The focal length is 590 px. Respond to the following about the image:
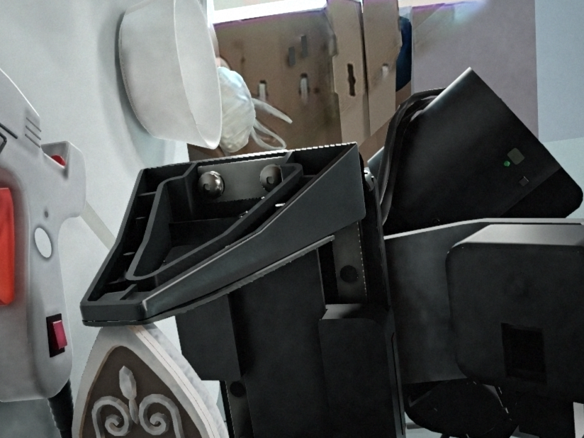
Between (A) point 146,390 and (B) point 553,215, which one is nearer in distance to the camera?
(A) point 146,390

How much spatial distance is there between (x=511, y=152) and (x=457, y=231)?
0.057 m

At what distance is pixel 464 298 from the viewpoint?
162 millimetres

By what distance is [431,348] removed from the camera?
0.197 metres

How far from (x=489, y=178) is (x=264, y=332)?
109mm

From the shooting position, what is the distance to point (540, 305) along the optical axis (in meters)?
0.148

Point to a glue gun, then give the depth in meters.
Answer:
[18, 241], 0.225 meters

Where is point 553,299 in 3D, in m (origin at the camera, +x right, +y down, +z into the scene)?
(0.065, 0.020, 0.146)

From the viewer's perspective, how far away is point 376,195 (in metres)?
0.184

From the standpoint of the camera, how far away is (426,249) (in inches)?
7.50

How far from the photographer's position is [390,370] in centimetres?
17.4

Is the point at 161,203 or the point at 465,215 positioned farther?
the point at 465,215

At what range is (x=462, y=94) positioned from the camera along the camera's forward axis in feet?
0.767

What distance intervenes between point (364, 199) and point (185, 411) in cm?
7.9

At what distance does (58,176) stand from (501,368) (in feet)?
0.634

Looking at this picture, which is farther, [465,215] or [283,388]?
[465,215]

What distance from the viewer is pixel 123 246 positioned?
14.1cm

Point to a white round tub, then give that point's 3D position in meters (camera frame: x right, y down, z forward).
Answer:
[153,42], at (-0.090, -0.114, 0.384)

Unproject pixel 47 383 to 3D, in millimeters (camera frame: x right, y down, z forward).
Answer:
(-94, 63, 224)
